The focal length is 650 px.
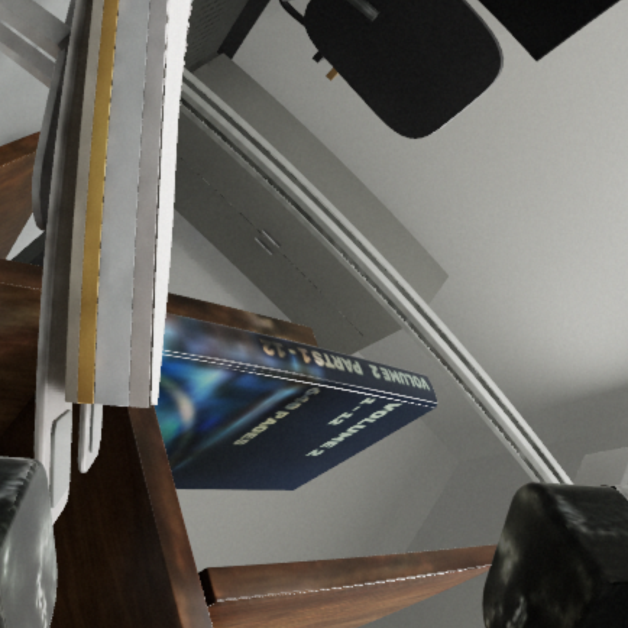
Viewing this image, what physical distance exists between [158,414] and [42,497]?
0.930 ft

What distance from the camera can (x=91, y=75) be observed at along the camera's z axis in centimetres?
8.7

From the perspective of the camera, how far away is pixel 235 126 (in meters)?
0.62

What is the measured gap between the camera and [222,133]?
0.62m

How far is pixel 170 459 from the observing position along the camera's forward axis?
15.05 inches

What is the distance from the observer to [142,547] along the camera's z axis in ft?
0.76

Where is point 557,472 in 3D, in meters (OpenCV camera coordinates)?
(0.274, 0.163, 0.679)

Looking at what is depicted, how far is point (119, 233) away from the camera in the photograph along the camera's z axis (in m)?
0.09

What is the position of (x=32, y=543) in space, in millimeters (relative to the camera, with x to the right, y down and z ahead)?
(-23, 18, 47)

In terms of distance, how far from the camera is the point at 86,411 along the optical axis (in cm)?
13.9

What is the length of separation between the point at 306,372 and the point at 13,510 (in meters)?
0.31

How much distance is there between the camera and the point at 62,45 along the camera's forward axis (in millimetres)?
103

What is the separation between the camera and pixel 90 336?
0.267 ft

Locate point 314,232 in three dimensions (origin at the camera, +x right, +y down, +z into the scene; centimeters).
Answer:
(0.2, -8.0, 63.7)
